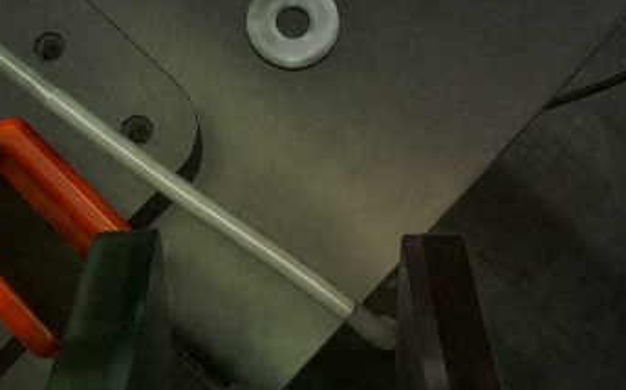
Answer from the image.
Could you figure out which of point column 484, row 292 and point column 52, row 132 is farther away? Point column 484, row 292.
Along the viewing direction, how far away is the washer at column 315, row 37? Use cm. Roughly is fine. 23 cm.
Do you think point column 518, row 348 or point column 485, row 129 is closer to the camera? Point column 485, row 129.
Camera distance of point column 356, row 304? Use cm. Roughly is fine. 20 cm.
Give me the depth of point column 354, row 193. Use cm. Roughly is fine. 23 cm.
